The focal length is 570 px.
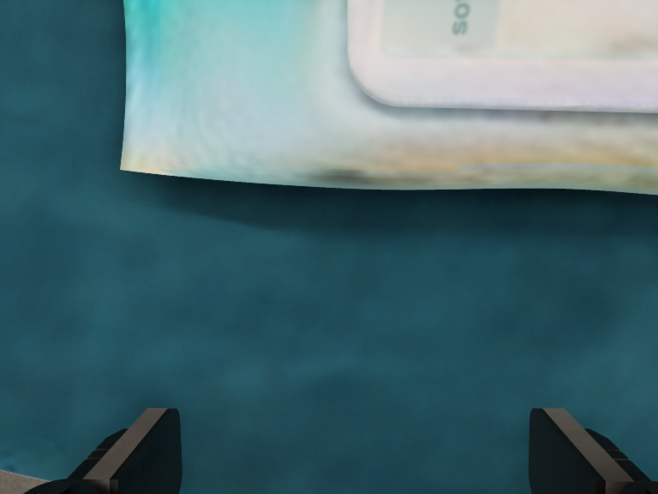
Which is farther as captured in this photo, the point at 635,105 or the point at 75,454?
the point at 75,454

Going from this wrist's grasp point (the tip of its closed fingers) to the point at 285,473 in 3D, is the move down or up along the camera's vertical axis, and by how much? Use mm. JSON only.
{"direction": "down", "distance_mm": 21}

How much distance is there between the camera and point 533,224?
0.538ft

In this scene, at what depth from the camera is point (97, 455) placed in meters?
0.122

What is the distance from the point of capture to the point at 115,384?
0.173 metres

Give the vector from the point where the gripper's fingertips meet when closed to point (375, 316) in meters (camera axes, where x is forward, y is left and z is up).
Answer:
(0.022, -0.008, 0.027)

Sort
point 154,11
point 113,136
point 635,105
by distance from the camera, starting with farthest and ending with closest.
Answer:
1. point 113,136
2. point 154,11
3. point 635,105

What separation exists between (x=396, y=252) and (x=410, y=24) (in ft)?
0.232

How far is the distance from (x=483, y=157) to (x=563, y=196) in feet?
0.168

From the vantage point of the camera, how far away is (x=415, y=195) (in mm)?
164

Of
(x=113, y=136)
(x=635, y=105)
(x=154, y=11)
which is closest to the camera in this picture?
(x=635, y=105)

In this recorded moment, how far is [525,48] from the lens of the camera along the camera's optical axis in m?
0.112

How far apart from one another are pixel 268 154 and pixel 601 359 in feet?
0.378

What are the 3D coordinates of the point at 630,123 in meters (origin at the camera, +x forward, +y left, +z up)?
(0.120, -0.063, 0.026)

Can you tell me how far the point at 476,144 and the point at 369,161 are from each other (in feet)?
0.076

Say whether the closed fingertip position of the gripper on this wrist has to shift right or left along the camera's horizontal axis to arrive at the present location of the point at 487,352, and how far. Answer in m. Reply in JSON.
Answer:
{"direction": "right", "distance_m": 0.041}

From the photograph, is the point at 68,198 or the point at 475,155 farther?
the point at 68,198

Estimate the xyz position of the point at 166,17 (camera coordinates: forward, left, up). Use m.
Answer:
(0.138, 0.039, 0.055)

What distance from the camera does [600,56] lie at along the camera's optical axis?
4.38 inches

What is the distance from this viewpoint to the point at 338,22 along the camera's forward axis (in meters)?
0.117

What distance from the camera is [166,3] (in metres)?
0.137

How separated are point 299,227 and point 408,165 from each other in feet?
0.162

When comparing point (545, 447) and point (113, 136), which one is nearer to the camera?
point (545, 447)

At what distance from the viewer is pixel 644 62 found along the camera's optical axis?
111 millimetres

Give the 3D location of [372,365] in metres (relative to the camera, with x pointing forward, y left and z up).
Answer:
(0.170, -0.013, -0.035)

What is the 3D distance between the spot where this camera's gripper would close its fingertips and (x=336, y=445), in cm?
3.0

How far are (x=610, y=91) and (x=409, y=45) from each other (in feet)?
0.133
